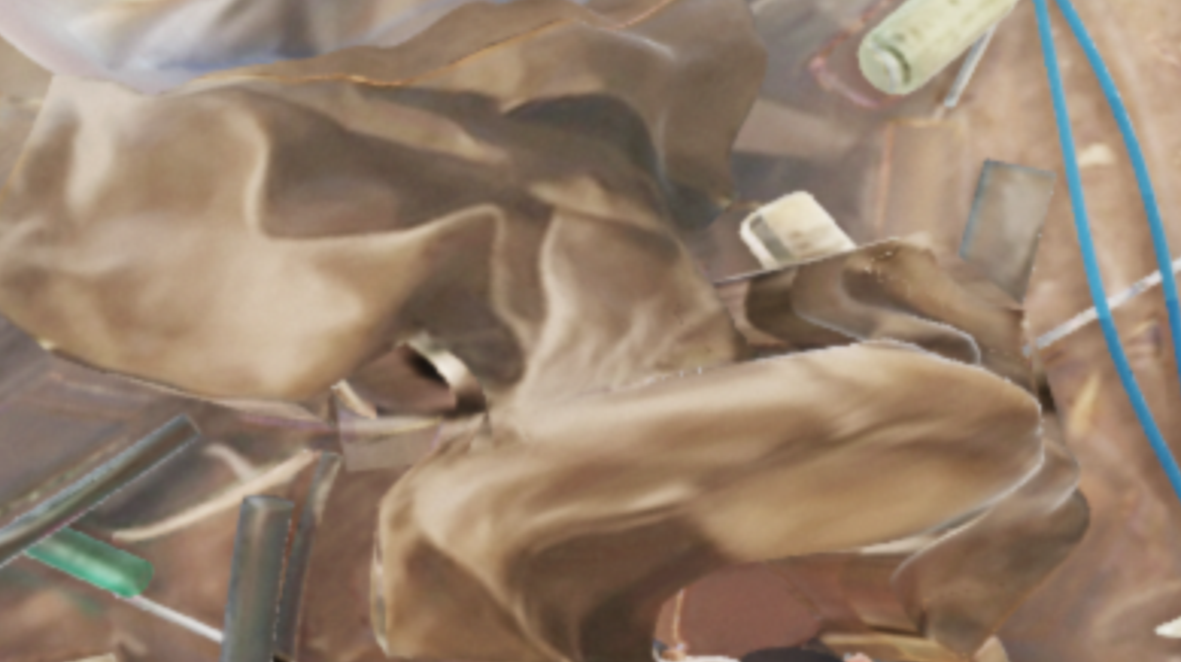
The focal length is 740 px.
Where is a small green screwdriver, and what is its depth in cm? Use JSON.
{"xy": [116, 569], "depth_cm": 24.1}
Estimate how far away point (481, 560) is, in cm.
20.4
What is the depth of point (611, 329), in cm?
19.2
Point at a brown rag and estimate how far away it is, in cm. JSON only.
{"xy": [675, 435], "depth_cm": 17.1}
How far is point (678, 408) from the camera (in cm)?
16.8
